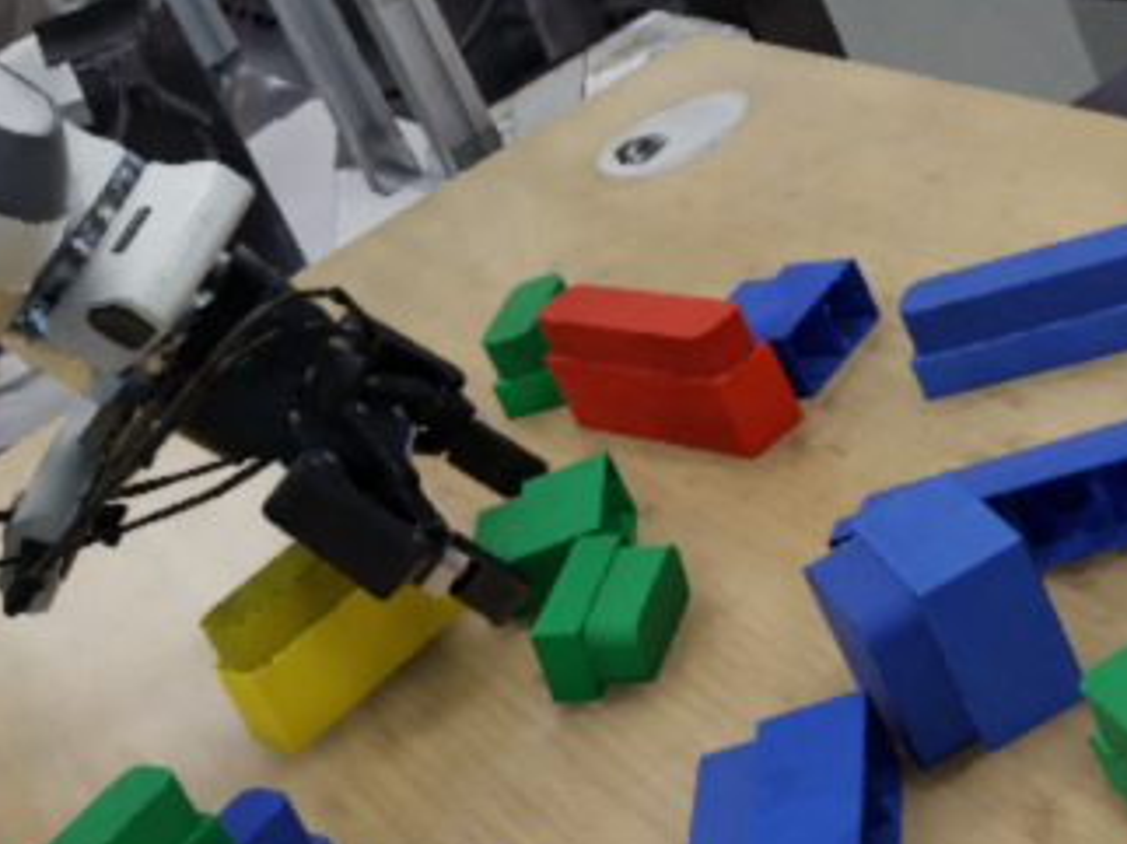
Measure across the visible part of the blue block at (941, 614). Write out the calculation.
Actual span ≈ 8.6 cm
Opposite edges: (882, 507), (1012, 742)
Apparent span = √((1012 − 882)² + (742 − 507)²) = 269 px
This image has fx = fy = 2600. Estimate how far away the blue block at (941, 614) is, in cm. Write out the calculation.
Distance = focal length × actual span ÷ apparent span = 2600 × 8.6 ÷ 269 = 83.1 cm
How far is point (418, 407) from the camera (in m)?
1.047
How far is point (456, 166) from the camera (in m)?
1.623
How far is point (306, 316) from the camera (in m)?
0.990
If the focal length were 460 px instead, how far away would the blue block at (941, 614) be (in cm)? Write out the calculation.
Distance = focal length × actual span ÷ apparent span = 460 × 8.6 ÷ 269 = 14.7 cm
